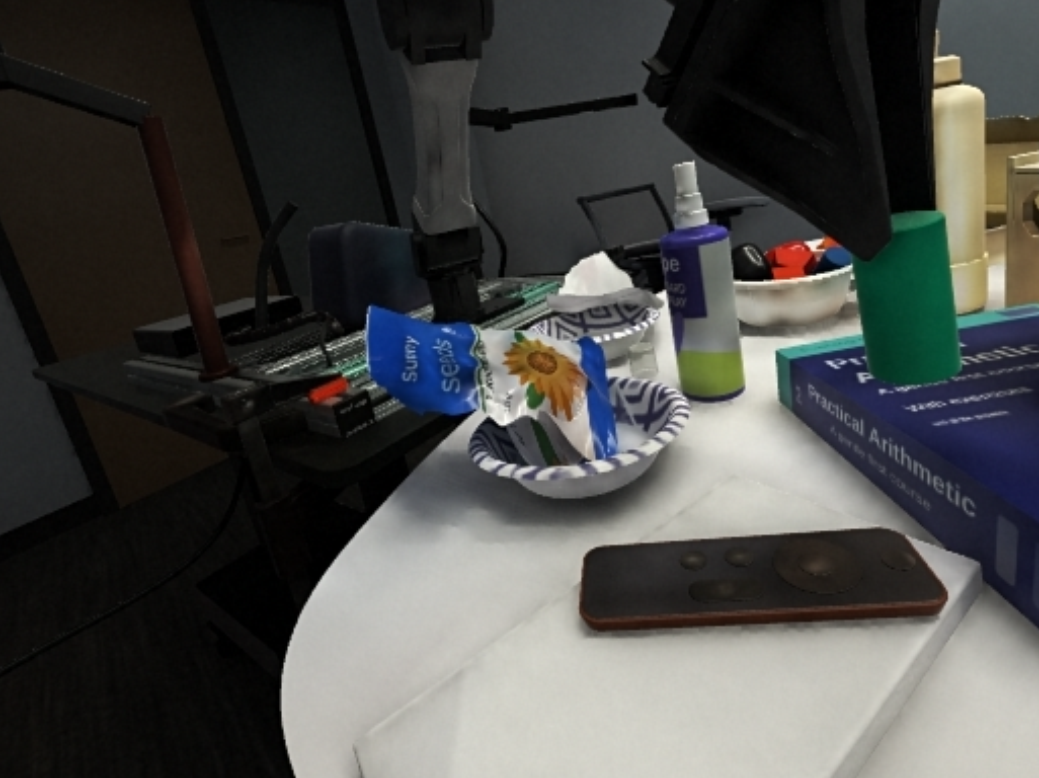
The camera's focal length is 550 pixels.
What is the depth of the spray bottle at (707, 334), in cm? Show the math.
Actual size: about 13.9 cm
Edge pixels: (692, 227), (717, 402)
Size in the image = sqrt((717 - 692)^2 + (402 - 227)^2) = 177 px
Distance from the camera = focal length * actual size / size in the image = 550 * 13.9 / 177 = 43.2 cm
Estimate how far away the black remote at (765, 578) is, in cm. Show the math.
Actual size: about 13.8 cm
Edge pixels: (581, 587), (931, 570)
Size in the image = sqrt((931 - 581)^2 + (587 - 570)^2) = 350 px
Distance from the camera = focal length * actual size / size in the image = 550 * 13.8 / 350 = 21.7 cm
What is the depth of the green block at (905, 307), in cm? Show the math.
Actual size: about 6.0 cm
Edge pixels: (895, 212), (914, 384)
Size in the image = sqrt((914 - 895)^2 + (384 - 212)^2) = 173 px
Distance from the camera = focal length * actual size / size in the image = 550 * 6.0 / 173 = 19.1 cm
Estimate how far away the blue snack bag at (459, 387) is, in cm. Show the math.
Actual size: about 16.3 cm
Edge pixels: (368, 374), (613, 409)
Size in the image = sqrt((613 - 368)^2 + (409 - 374)^2) = 247 px
Distance from the camera = focal length * actual size / size in the image = 550 * 16.3 / 247 = 36.3 cm
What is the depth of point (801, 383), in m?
0.373
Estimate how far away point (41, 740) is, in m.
1.212
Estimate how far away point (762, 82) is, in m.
0.187
